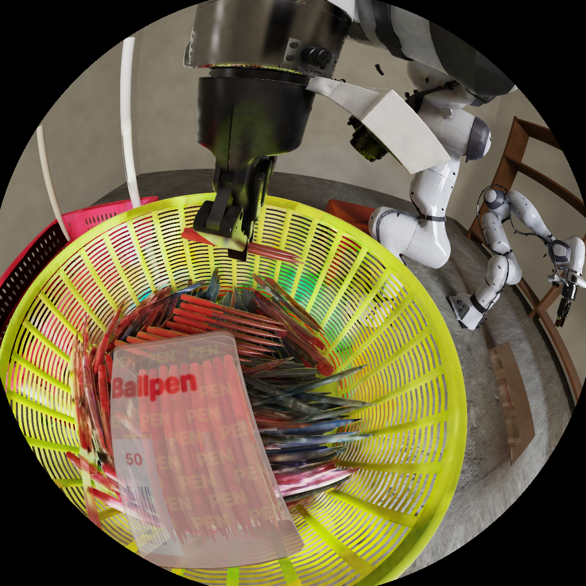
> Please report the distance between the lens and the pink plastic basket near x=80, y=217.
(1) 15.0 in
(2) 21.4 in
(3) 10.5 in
1
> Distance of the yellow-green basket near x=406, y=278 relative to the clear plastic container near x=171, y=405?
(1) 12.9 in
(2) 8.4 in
2
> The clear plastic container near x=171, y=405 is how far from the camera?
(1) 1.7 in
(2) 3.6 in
2
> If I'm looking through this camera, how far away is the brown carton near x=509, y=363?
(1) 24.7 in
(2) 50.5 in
1
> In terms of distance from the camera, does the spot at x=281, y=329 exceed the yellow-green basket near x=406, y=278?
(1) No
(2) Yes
2
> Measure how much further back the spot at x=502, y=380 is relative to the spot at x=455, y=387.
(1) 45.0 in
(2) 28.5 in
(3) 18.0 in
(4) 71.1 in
3
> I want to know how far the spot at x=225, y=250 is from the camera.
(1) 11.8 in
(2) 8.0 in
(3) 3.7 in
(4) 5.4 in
1
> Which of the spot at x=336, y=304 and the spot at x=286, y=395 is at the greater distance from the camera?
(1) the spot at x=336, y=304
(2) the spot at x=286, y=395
1
